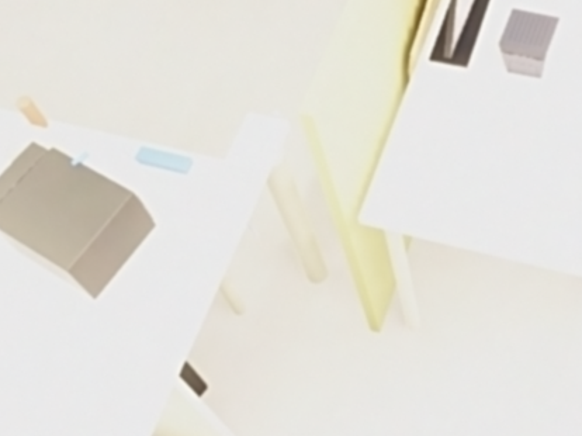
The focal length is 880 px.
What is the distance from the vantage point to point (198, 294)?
1849mm

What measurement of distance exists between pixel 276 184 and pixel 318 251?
41.9 centimetres

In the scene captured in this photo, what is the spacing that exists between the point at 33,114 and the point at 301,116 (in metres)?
0.75

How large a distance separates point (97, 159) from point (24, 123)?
0.752ft

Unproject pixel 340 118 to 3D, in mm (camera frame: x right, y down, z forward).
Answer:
(101, -201, 1775)

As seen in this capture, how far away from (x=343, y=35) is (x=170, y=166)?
52.2 centimetres

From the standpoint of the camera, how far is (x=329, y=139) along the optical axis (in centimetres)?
174.0

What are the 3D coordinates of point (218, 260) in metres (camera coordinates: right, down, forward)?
(-0.146, 0.086, 1.877)

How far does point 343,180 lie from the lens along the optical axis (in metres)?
1.89

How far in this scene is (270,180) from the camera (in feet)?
7.09

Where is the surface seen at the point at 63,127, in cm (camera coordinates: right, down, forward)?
(-52.4, -21.6, 213.0)

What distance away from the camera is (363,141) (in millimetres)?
1960

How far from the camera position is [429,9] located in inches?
80.67

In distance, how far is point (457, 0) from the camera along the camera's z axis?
6.156ft

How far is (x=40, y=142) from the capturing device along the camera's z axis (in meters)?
2.01

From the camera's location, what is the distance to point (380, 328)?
2.55m
